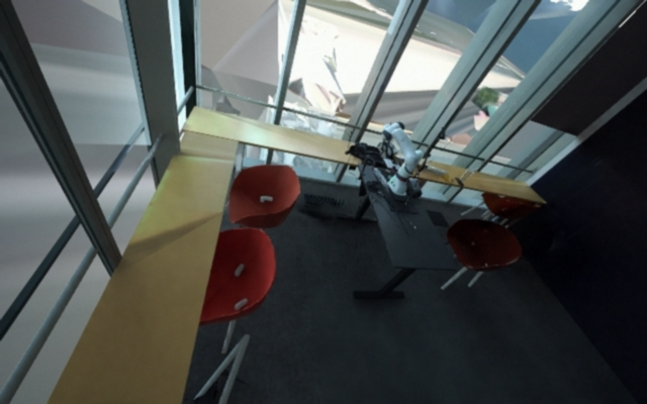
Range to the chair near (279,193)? 2.44 metres
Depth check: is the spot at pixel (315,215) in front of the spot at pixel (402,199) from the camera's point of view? Nope
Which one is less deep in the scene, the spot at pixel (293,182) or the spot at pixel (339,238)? The spot at pixel (293,182)
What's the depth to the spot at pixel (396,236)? 2.04 metres
